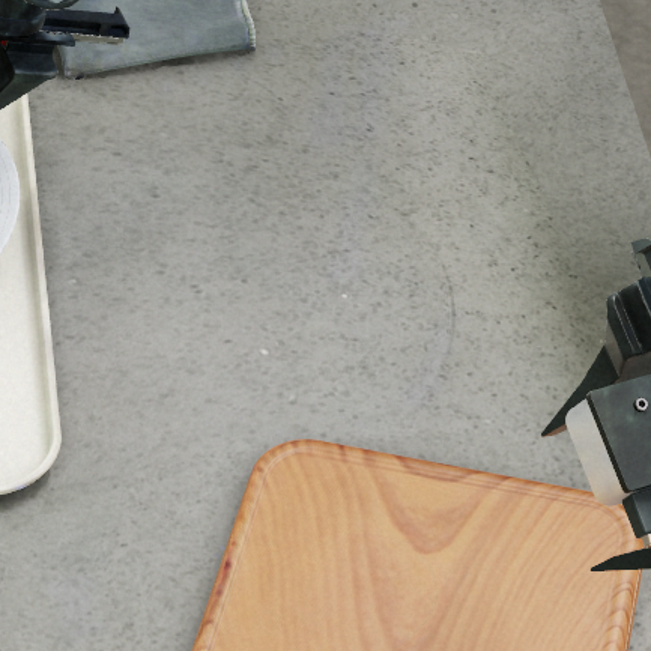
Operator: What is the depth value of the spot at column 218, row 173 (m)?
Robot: 1.51
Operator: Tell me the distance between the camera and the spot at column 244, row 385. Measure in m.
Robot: 1.39
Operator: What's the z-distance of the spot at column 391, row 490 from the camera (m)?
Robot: 1.31
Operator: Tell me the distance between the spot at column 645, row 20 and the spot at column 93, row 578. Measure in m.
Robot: 1.73
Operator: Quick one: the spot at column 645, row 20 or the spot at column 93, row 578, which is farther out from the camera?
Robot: spot at column 645, row 20
